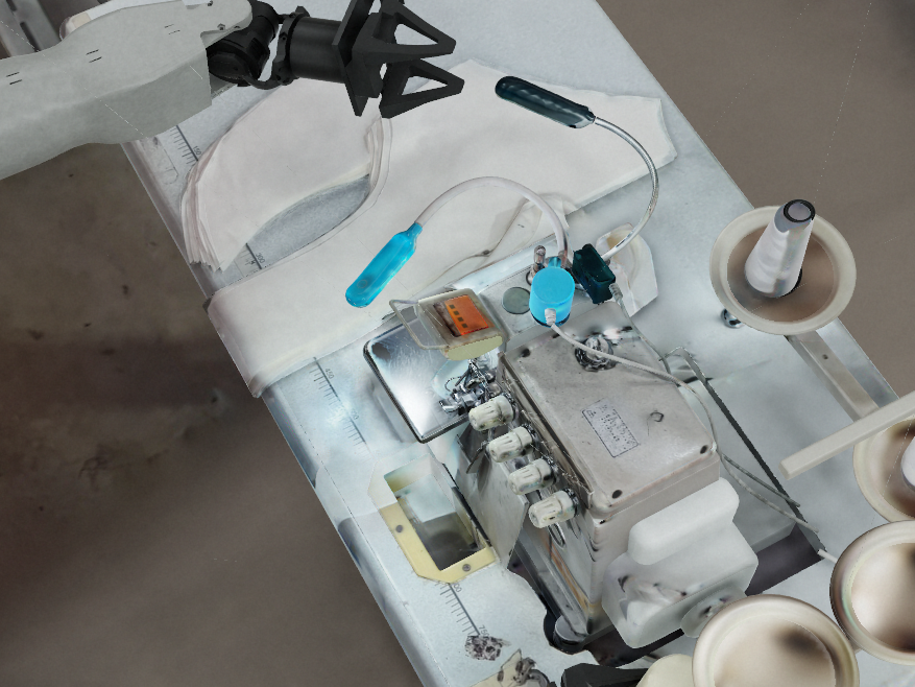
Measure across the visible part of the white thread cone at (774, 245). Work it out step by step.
Physical span ≈ 4.4 cm
Opposite edges: (757, 242), (805, 252)
Span in pixels = √((805 - 757)² + (252 - 242)²) = 49 px
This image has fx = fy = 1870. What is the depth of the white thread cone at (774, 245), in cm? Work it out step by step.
Distance from the camera = focal length × physical span / span in pixels = 1870 × 4.4 / 49 = 167.9 cm
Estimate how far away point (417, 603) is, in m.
1.70
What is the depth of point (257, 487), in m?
2.59
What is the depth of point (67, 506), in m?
2.58
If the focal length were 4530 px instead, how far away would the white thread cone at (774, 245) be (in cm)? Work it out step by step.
Distance from the camera = focal length × physical span / span in pixels = 4530 × 4.4 / 49 = 406.8 cm
